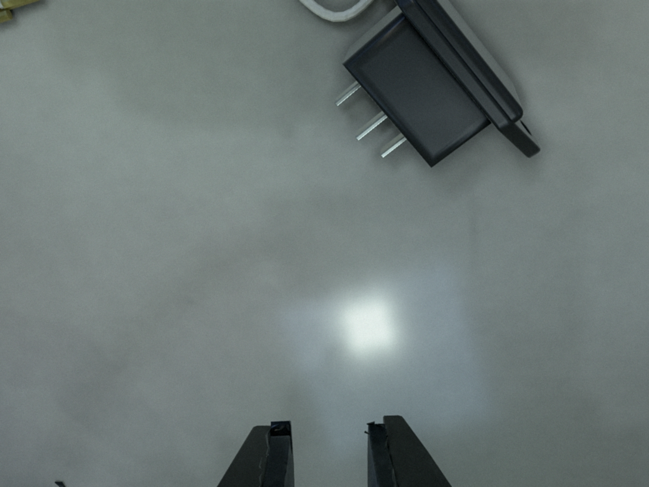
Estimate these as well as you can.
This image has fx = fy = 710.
<question>How far does the white wire at (362, 6) sit from the point at (426, 49)? I need it in m.</question>
<answer>~0.020 m</answer>
<question>Camera-to-white wire at (362, 6) range? I need it in m.</question>
<answer>~0.138 m</answer>
<question>What's the depth to the point at (515, 95)? I need it in m.</question>
<answer>~0.132 m</answer>
<question>How much distance separates the camera from the point at (285, 484)? I need it in m.</question>
<answer>~0.082 m</answer>
<question>If you measured straight from the point at (493, 110) to the point at (369, 46) with a ruler, what would you get? I need it in m.</question>
<answer>~0.025 m</answer>
<question>What depth would a depth sensor at the camera report for the point at (417, 100)? I need it in m.</question>
<answer>~0.129 m</answer>
<question>What's the length of the vector from the point at (417, 100) to the point at (515, 95)? I need it in m.</question>
<answer>~0.019 m</answer>
